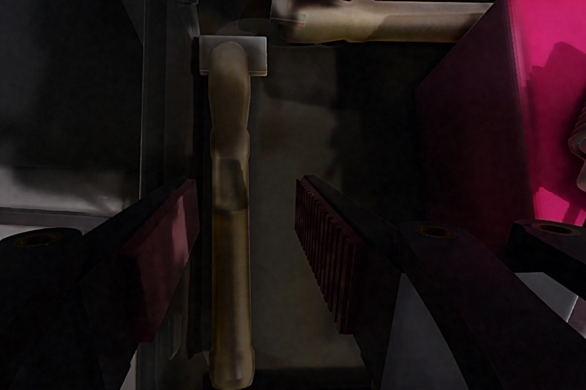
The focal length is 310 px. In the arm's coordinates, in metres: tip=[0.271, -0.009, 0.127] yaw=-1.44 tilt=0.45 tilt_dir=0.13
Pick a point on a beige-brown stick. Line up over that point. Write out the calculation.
Beige-brown stick: pixel (231, 177)
Spot straight below the gripper: (247, 219)
Error right in the image ≈ -0.008 m
Error up in the image ≈ 0.021 m
Image right, in the arm's axes = (cos(yaw), sin(yaw)) = (cos(-1.44), sin(-1.44)) = (0.130, -0.991)
Image up, in the arm's axes = (-sin(yaw), cos(yaw)) = (0.991, 0.130)
Move = error right · image right + error up · image up = -0.008 · (0.130, -0.991) + 0.021 · (0.991, 0.130) = (0.020, 0.011) m
Target = tip + move = (0.271, -0.009) + (0.020, 0.011) = (0.291, 0.002) m
Length of the move = √(0.020² + 0.011²) = 0.023 m
Lined up to begin with (within 0.02 m)? 0.023 ≥ 0.02, so no
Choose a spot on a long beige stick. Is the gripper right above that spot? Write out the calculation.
Long beige stick: pixel (390, 26)
Spot straight below the gripper: (247, 219)
Error right in the image ≈ 0.082 m
Error up in the image ≈ 0.110 m
Image right, in the arm's axes = (cos(yaw), sin(yaw)) = (cos(-1.44), sin(-1.44)) = (0.130, -0.991)
Image up, in the arm's axes = (-sin(yaw), cos(yaw)) = (0.991, 0.130)
Move = error right · image right + error up · image up = 0.082 · (0.130, -0.991) + 0.110 · (0.991, 0.130) = (0.120, -0.067) m
Target = tip + move = (0.271, -0.009) + (0.120, -0.067) = (0.391, -0.076) m
Length of the move = √(0.120² + (-0.067)²) = 0.137 m
Lined up (within 0.02 m)? 0.137 ≥ 0.02, so no
